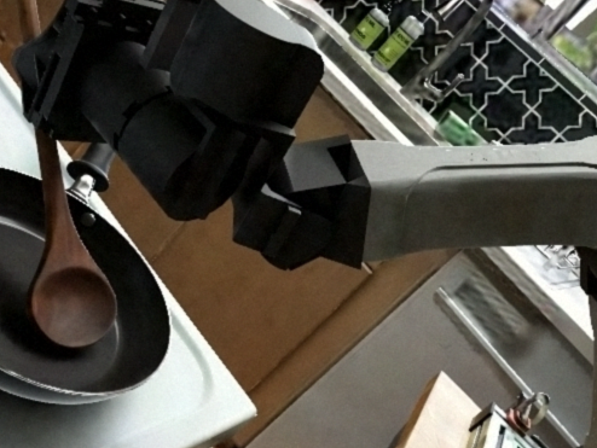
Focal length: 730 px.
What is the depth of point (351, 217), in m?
0.414
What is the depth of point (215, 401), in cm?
57.6
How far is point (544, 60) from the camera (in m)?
2.080
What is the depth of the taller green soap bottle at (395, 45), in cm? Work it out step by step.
Real span ≈ 20.7 cm
Endpoints: (376, 67), (425, 13)
Span in pixels = sqrt((425 - 376)^2 + (67 - 13)^2) = 73 px
Distance from the camera = focal length * real span / span in pixels = 730 * 20.7 / 73 = 207.0 cm
